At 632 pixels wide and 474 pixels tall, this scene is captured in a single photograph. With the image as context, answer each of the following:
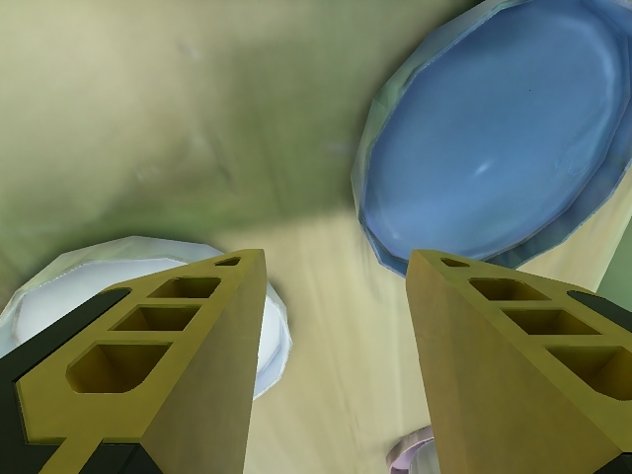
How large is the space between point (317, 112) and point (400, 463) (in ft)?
1.29

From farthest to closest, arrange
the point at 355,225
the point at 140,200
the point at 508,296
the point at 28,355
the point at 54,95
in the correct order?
1. the point at 355,225
2. the point at 140,200
3. the point at 54,95
4. the point at 508,296
5. the point at 28,355

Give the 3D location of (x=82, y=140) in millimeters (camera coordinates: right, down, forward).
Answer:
(-88, -36, 126)

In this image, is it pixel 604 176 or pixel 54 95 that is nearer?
pixel 54 95

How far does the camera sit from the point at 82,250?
5.83 inches

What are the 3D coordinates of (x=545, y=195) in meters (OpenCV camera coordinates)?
(0.127, -0.023, 0.184)

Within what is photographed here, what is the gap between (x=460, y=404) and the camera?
6.4 centimetres

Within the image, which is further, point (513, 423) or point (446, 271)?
point (446, 271)

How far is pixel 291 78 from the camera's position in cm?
12.8

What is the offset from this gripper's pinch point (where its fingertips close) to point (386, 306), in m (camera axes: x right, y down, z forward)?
(0.040, 0.038, 0.123)

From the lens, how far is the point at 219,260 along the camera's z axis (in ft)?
0.26

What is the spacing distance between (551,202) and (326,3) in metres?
0.16

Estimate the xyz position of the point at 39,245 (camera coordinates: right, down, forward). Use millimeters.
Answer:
(-122, 4, 146)

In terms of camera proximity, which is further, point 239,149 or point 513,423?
point 239,149

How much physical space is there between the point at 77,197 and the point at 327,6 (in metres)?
0.12

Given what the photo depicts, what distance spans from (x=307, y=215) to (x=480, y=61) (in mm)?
98

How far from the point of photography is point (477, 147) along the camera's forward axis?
158 mm

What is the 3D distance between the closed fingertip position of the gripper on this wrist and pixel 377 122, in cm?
6.6

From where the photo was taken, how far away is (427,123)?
147mm

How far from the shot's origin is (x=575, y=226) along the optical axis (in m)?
0.19

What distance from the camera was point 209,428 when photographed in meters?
0.05

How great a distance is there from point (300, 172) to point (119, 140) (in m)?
0.07

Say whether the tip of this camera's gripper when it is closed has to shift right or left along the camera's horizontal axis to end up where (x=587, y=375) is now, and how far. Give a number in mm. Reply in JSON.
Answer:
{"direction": "right", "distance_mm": 36}

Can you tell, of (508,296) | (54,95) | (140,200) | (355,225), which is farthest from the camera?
(355,225)

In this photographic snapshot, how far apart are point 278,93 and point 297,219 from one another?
5.9 centimetres

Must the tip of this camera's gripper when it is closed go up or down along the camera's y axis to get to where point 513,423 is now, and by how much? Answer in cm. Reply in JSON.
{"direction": "down", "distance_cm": 1.9}

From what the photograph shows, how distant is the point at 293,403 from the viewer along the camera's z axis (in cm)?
26.1
